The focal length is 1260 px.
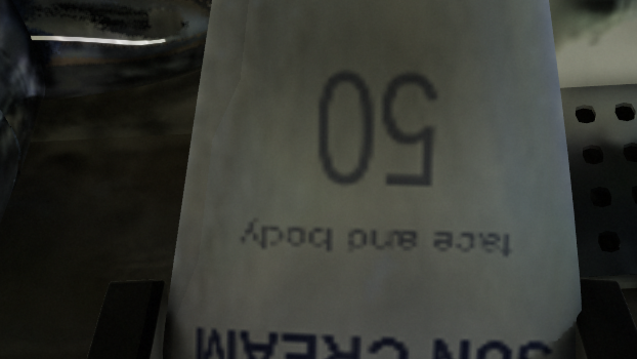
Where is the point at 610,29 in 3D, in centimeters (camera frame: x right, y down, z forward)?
(7.2, -3.7, 31.2)

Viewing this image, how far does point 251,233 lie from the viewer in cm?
13.7

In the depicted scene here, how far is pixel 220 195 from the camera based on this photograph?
5.47 inches

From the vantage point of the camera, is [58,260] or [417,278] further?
[58,260]

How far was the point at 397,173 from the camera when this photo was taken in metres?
0.13

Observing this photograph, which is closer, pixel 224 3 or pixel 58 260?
pixel 224 3

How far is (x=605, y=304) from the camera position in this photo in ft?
0.48

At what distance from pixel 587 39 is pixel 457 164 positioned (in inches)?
7.52

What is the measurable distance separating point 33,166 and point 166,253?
0.05 metres

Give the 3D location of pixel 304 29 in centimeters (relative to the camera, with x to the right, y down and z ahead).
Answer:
(-0.1, -1.6, 13.2)

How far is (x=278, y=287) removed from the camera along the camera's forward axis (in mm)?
136

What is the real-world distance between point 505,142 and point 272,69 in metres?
0.03

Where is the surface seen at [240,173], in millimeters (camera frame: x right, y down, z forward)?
(-9, -1, 137)

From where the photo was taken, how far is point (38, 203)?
32.4cm

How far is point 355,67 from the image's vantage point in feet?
0.43

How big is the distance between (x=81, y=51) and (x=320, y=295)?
0.17 meters

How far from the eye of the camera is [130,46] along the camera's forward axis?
0.29m

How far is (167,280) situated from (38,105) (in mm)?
52

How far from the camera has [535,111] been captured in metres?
0.14
